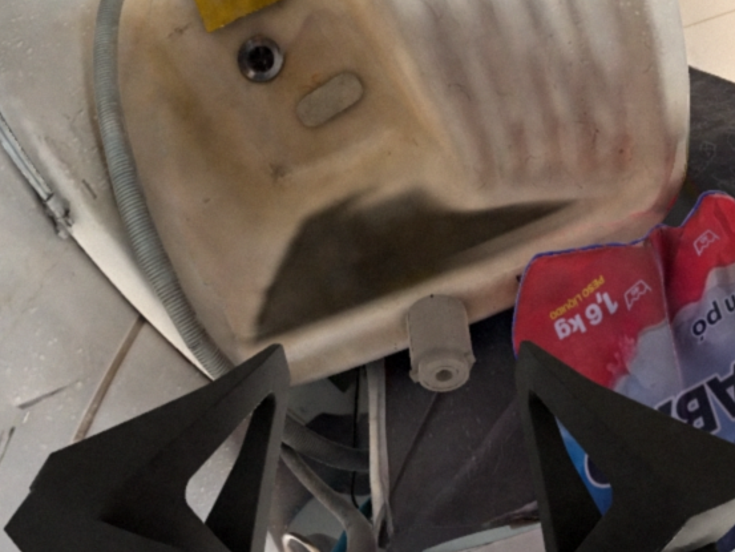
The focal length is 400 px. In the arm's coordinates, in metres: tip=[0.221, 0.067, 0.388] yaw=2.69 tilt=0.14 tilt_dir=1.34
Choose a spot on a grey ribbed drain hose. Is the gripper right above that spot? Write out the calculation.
Grey ribbed drain hose: pixel (162, 283)
Going straight down, the gripper lands at: (394, 85)
Offset right in the image ~ -0.196 m
Offset up in the image ~ -0.089 m
Image right, in the arm's axes = (cos(yaw), sin(yaw)) = (cos(2.69), sin(2.69)) = (-0.900, 0.436)
Image up, in the arm's axes = (-sin(yaw), cos(yaw)) = (-0.436, -0.900)
Move = offset right * image right + offset up * image up = -0.196 * (-0.900, 0.436) + (-0.089) * (-0.436, -0.900) = (0.215, -0.005) m
New position = tip + move = (0.221, 0.067) + (0.215, -0.005) = (0.436, 0.062) m
Distance to move = sqrt(0.215**2 + (-0.005)**2) = 0.215 m
Lined up (within 0.02 m)? 0.215 >= 0.02, so no
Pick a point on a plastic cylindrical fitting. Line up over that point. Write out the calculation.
Plastic cylindrical fitting: pixel (447, 370)
Going straight down, the gripper lands at: (394, 85)
Offset right in the image ~ 0.030 m
Offset up in the image ~ -0.133 m
Image right, in the arm's axes = (cos(yaw), sin(yaw)) = (cos(2.69), sin(2.69)) = (-0.900, 0.436)
Image up, in the arm's axes = (-sin(yaw), cos(yaw)) = (-0.436, -0.900)
Move = offset right * image right + offset up * image up = 0.030 * (-0.900, 0.436) + (-0.133) * (-0.436, -0.900) = (0.031, 0.133) m
New position = tip + move = (0.221, 0.067) + (0.031, 0.133) = (0.252, 0.200) m
Distance to move = sqrt(0.031**2 + 0.133**2) = 0.137 m
Already lined up (within 0.02 m)? 0.137 >= 0.02, so no
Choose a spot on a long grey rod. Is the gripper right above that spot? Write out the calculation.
Long grey rod: pixel (25, 162)
Going straight down, the gripper lands at: (394, 85)
Offset right in the image ~ -0.281 m
Offset up in the image ~ 0.037 m, ignoring height (the point only appears below the landing spot because of the viewpoint)
Image right, in the arm's axes = (cos(yaw), sin(yaw)) = (cos(2.69), sin(2.69)) = (-0.900, 0.436)
Image up, in the arm's axes = (-sin(yaw), cos(yaw)) = (-0.436, -0.900)
Move = offset right * image right + offset up * image up = -0.281 * (-0.900, 0.436) + 0.037 * (-0.436, -0.900) = (0.237, -0.156) m
New position = tip + move = (0.221, 0.067) + (0.237, -0.156) = (0.458, -0.089) m
Distance to move = sqrt(0.237**2 + (-0.156)**2) = 0.284 m
Lined up (within 0.02 m)? 0.284 >= 0.02, so no
